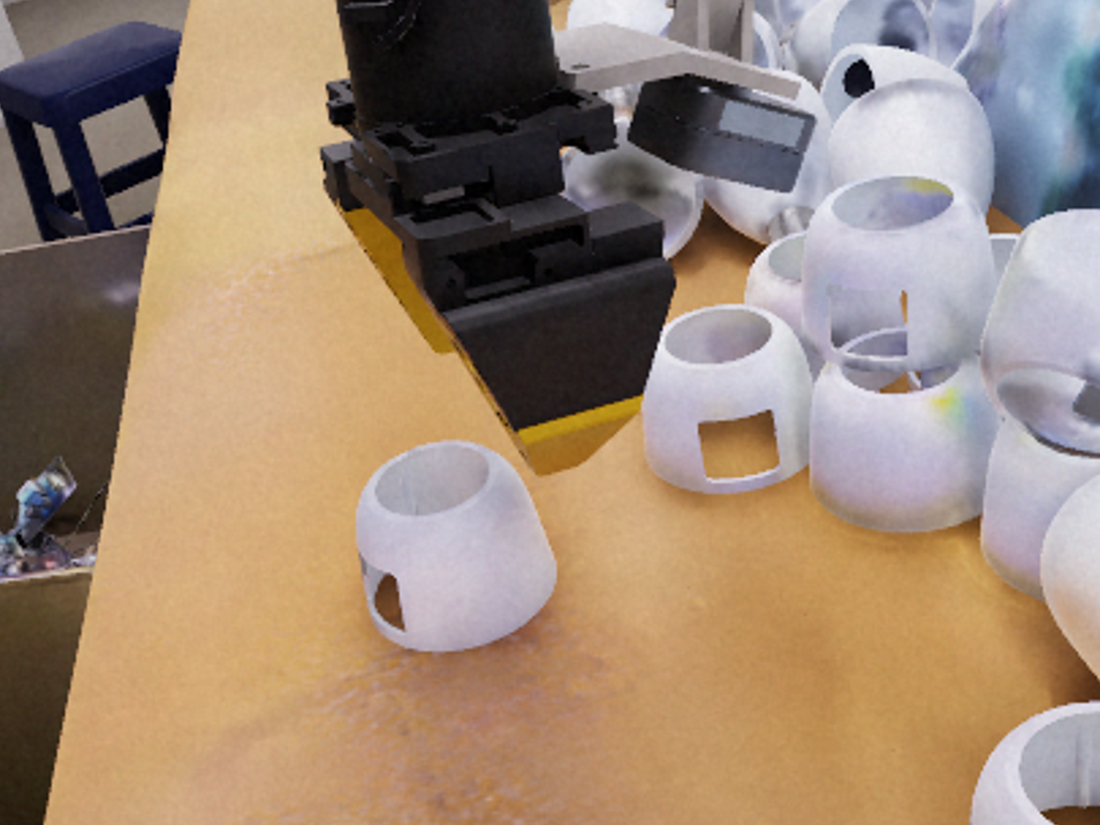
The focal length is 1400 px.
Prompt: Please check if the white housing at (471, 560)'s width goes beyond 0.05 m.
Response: yes

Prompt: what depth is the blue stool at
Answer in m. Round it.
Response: 2.2 m.

